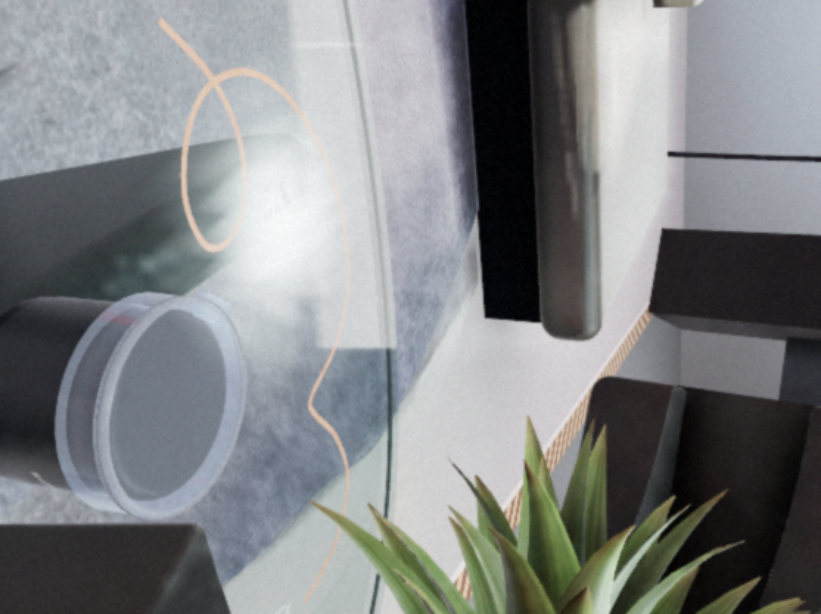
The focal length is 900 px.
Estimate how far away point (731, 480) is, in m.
0.202
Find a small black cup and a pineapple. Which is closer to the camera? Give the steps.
Small black cup: pixel (131, 404), depth ≈ 25.8 cm
Pineapple: pixel (556, 591), depth ≈ 12.8 cm
Depths: 12.8 < 25.8
Closer to the camera: pineapple
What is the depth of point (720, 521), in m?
0.201
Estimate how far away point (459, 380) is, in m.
1.816
